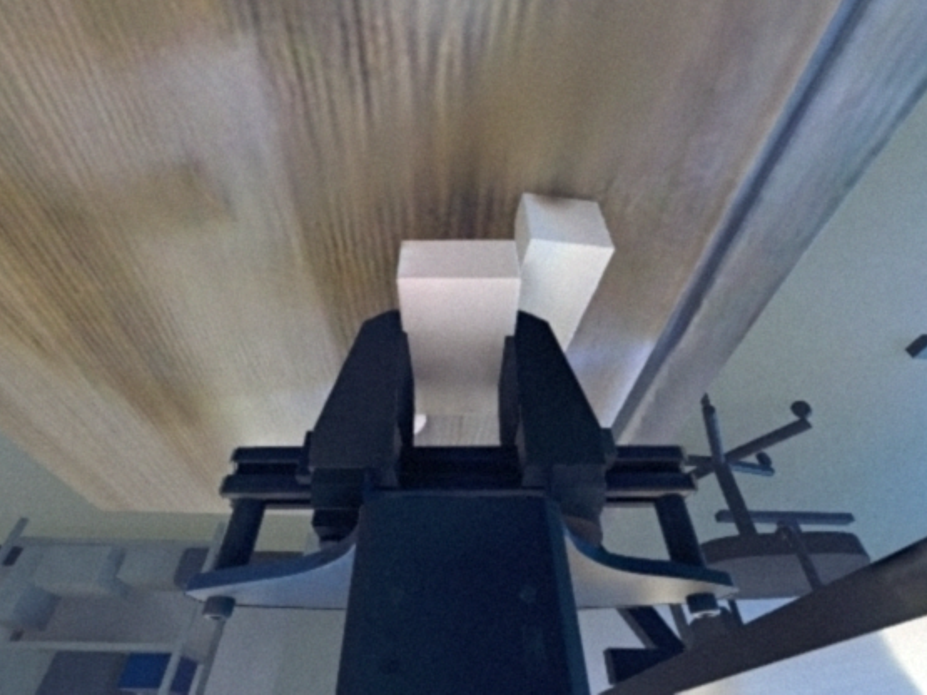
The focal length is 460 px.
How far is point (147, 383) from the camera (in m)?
0.267
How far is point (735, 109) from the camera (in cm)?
15.4
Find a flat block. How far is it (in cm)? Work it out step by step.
Pixel: (460, 306)
Opposite edges: (402, 327), (514, 327)
Size in pixels = 514 - 402 = 112 px
Actual size ≈ 2.8 cm
Distance from the camera = focal length × actual size / size in pixels = 460 × 2.8 / 112 = 11.5 cm
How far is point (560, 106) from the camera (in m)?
0.153
